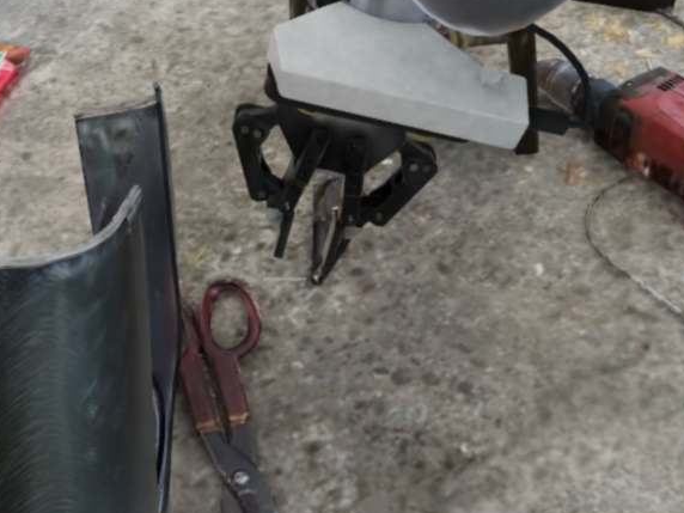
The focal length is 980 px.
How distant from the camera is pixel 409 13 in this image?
0.548m

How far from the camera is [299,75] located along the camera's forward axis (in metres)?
0.504

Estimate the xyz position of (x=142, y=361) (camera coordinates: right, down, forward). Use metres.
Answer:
(-0.083, 0.044, 0.406)

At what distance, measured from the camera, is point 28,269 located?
338 millimetres

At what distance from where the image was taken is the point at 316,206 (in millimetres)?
799

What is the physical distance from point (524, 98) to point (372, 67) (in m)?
0.084

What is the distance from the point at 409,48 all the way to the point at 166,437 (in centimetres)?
25.1

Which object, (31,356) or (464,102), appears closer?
(31,356)

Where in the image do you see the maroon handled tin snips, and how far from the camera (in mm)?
(234,457), 641 mm

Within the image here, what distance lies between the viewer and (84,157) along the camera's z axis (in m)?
0.644

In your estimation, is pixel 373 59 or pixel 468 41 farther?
pixel 468 41

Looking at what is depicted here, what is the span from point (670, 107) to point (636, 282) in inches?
5.74

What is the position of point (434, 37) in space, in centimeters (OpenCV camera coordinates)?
(5.1, -12.0, 54.9)

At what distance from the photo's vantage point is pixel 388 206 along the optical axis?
2.138ft

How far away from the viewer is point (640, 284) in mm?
739

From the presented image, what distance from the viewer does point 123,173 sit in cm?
64.2

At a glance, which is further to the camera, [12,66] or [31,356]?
[12,66]

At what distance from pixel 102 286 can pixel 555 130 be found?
0.286 meters
